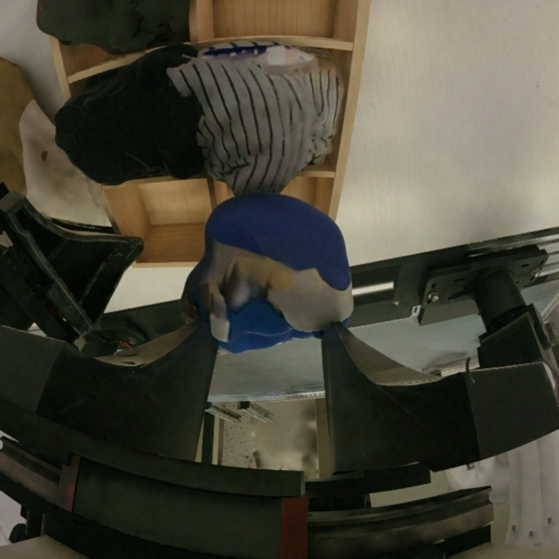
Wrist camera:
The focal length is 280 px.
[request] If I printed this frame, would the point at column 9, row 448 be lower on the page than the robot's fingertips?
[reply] Yes.
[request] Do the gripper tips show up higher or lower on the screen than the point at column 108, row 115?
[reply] The gripper tips are lower in the frame.
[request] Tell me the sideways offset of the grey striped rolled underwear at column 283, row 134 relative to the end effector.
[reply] Close to 0.3 centimetres to the right.
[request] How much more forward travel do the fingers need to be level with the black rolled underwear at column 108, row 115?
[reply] Roughly 3.6 centimetres.
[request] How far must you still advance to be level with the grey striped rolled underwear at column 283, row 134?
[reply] 4.9 centimetres.
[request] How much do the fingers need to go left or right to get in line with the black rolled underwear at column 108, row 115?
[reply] Roughly 7.6 centimetres to the left.
